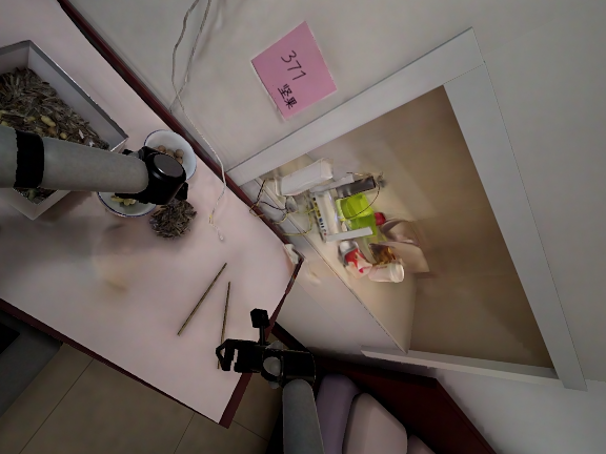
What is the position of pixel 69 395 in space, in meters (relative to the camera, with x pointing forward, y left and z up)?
(0.974, 0.950, -0.685)

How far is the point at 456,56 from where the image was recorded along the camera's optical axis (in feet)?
1.590

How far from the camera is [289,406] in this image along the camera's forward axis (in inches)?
17.43

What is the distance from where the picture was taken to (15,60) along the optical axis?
43.9 centimetres

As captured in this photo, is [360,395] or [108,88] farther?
[360,395]

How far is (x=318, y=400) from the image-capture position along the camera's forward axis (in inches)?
62.14

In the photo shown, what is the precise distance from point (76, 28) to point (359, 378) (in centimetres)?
191.0

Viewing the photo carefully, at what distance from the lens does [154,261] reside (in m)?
0.635

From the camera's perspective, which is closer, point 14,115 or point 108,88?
point 14,115

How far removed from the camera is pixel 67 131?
1.689ft

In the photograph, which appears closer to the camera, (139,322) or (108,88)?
(139,322)

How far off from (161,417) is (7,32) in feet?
4.997

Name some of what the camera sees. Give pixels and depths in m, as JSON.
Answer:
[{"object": "small white bowl", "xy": [175, 143], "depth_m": 0.698}]

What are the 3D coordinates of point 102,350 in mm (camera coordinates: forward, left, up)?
(519, 427, -262)

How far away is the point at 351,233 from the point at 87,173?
2.559ft

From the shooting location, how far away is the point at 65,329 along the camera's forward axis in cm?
47.7

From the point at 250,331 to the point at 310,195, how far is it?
1.675 ft

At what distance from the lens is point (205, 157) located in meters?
0.803
